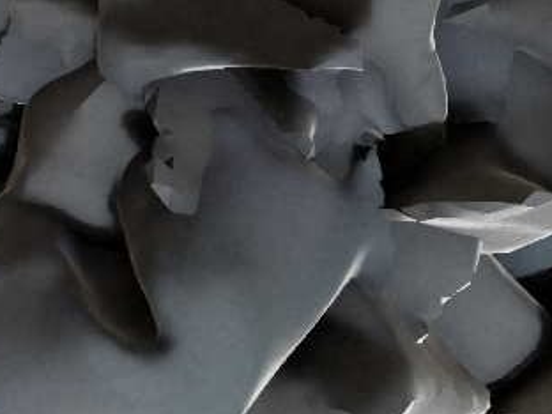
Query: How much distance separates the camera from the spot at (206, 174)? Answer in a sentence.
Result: From where the picture was taken, the spot at (206, 174) is about 27.1 cm away.
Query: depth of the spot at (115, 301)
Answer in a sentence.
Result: Along the camera's viewing axis, the spot at (115, 301) is 26.1 cm out.
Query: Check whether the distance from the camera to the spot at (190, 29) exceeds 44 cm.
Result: No
